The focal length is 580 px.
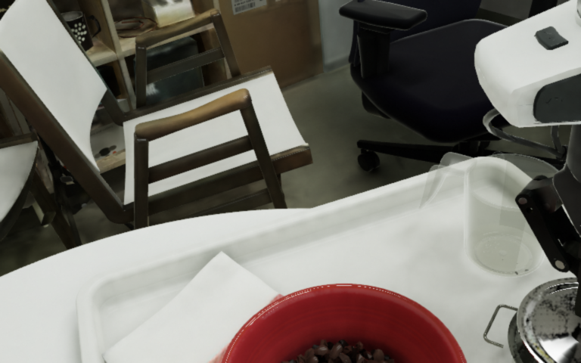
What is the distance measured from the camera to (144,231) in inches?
24.81

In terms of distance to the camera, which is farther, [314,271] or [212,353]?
[314,271]

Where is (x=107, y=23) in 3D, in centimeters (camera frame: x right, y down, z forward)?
(-53.4, -46.3, 170.9)

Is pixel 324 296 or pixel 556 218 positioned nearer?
pixel 556 218

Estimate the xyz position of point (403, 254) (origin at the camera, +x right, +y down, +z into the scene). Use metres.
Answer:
(0.107, 0.069, 0.554)

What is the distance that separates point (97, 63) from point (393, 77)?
0.89 metres

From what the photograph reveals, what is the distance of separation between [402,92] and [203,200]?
2.668 feet

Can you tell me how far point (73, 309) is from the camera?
0.55 m

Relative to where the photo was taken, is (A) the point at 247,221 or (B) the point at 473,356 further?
(A) the point at 247,221

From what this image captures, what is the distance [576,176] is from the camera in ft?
1.03

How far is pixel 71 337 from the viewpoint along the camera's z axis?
517mm

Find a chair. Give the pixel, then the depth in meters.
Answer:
[198,156], 1.167 meters

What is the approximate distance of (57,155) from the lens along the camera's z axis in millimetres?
1132

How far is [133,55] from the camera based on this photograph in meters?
2.10

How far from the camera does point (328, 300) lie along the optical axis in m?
0.45

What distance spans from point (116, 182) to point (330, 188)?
75.4 centimetres

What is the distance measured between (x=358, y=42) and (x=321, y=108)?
0.86 m

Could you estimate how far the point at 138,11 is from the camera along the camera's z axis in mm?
2045
